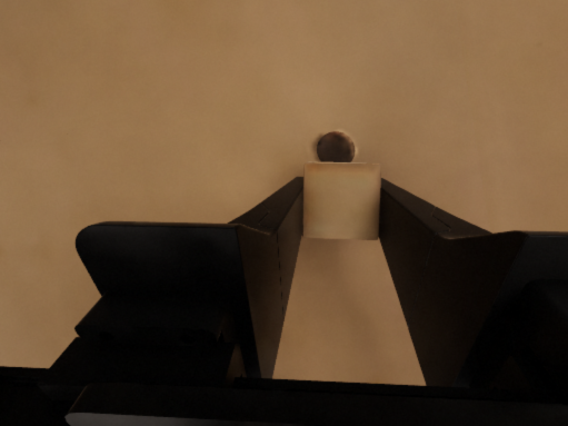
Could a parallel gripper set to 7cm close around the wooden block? yep
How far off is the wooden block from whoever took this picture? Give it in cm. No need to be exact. 10cm
